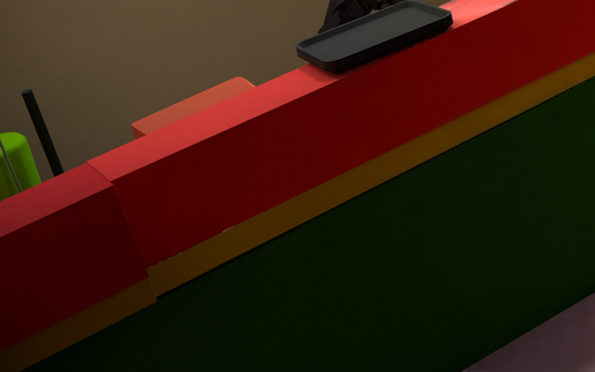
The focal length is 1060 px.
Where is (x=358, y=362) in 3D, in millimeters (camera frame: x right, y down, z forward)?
(217, 625, 3747)

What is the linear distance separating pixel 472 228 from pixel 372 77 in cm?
74.1

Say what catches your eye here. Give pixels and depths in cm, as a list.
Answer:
- dark serving tray (351,32): 369.2 cm

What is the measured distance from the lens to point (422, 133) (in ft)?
11.841

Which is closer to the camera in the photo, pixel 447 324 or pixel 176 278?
pixel 176 278

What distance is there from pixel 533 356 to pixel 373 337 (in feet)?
2.150

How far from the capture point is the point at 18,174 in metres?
4.794

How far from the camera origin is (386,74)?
3480mm

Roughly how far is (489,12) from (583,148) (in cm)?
72.0

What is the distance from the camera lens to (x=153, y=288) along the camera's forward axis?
3299mm

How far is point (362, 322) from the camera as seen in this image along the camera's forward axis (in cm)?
370.7

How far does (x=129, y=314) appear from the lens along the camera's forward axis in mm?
3275

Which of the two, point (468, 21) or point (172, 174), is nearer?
point (172, 174)

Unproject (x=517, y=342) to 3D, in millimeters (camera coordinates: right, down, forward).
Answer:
(841, 597, 4056)

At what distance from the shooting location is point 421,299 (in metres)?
3.805

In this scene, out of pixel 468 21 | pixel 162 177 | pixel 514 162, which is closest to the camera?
pixel 162 177

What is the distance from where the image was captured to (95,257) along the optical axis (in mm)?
3145

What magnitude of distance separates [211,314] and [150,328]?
0.207 metres
